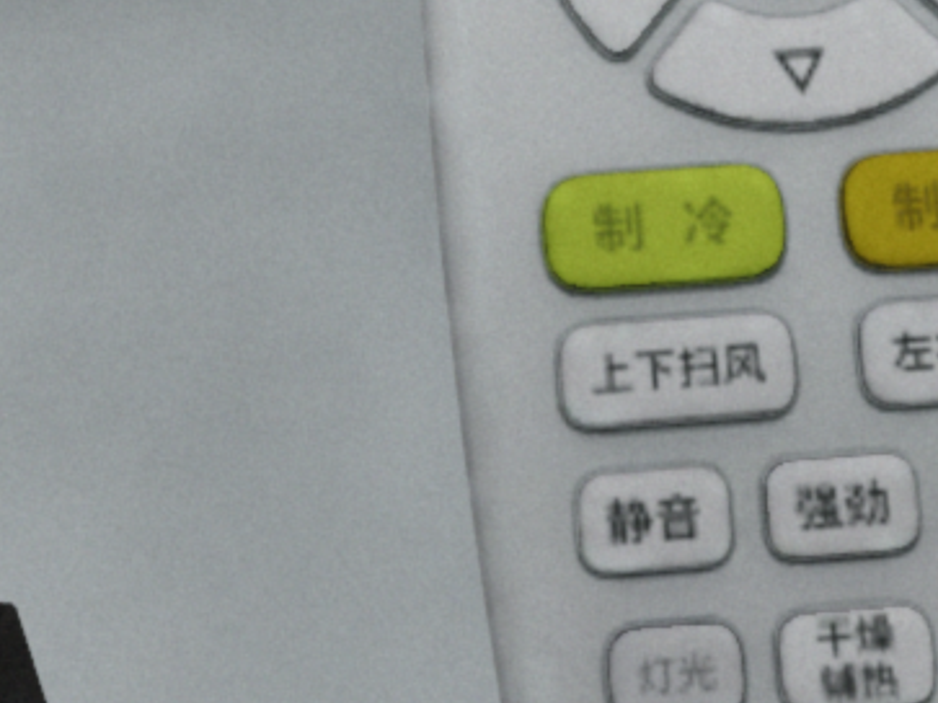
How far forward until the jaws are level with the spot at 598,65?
3.0cm
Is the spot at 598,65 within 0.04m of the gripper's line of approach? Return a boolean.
True
